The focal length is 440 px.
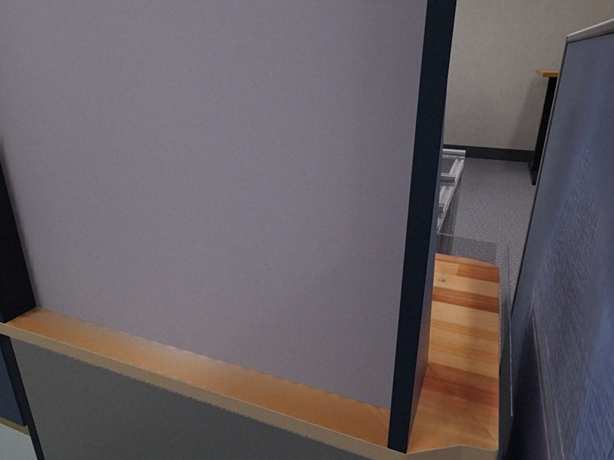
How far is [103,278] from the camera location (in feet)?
1.130

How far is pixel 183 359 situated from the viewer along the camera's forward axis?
326mm

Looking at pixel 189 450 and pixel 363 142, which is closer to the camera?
pixel 363 142

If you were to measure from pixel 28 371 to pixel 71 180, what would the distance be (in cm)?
18.1

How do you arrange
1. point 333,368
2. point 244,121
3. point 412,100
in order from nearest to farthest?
point 412,100
point 244,121
point 333,368

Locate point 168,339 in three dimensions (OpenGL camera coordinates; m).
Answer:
(-0.107, -0.085, -0.339)

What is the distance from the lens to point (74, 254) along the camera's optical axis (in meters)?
0.348

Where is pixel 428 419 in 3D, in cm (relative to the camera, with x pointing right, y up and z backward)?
(7.5, -11.8, -27.3)

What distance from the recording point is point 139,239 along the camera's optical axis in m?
0.315

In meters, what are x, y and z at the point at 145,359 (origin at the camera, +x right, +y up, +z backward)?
(-0.120, -0.096, -0.326)

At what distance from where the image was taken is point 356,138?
0.750 ft

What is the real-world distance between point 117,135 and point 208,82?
8.1 cm

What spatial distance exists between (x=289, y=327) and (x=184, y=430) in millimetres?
118

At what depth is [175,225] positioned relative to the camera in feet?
0.973

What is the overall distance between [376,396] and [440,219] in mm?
439

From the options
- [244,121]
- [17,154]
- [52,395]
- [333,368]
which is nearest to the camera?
[244,121]

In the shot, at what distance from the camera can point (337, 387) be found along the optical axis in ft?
0.952

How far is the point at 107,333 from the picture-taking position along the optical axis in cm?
35.5

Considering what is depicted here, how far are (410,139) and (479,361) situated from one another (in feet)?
0.636

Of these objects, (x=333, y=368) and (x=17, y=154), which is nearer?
(x=333, y=368)

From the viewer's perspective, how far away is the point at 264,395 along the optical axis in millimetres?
292

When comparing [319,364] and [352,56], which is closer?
[352,56]

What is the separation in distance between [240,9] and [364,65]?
0.073m
